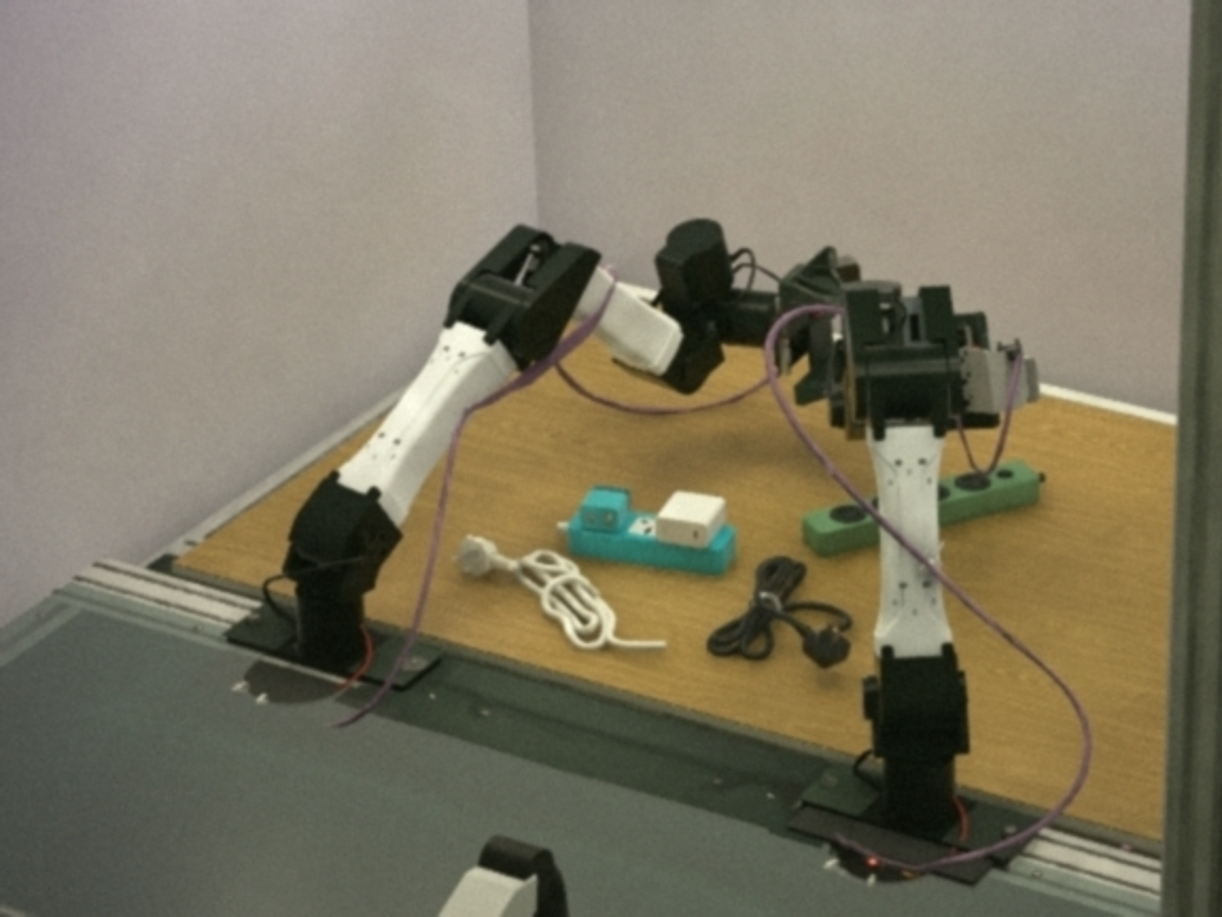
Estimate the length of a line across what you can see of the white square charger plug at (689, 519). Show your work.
True size ≈ 6.5 cm
Edges: (656, 517), (723, 522)
Size in pixels = √((723 - 656)² + (522 - 517)²) = 67 px
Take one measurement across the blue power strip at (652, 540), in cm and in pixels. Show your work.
True size ≈ 17.6 cm
Edges: (557, 526), (735, 552)
Size in pixels = √((735 - 557)² + (552 - 526)²) = 180 px
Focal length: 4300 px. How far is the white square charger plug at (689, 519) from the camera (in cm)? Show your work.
Distance = focal length × true size / size in pixels = 4300 × 6.5 / 67 = 417.2 cm
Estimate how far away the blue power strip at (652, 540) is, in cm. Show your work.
Distance = focal length × true size / size in pixels = 4300 × 17.6 / 180 = 420.4 cm
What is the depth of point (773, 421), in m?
4.352
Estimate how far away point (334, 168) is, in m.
4.308
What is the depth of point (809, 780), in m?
3.745
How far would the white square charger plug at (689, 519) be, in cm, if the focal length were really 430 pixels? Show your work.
Distance = focal length × true size / size in pixels = 430 × 6.5 / 67 = 41.7 cm
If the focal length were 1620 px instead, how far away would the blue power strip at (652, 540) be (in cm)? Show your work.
Distance = focal length × true size / size in pixels = 1620 × 17.6 / 180 = 158.4 cm
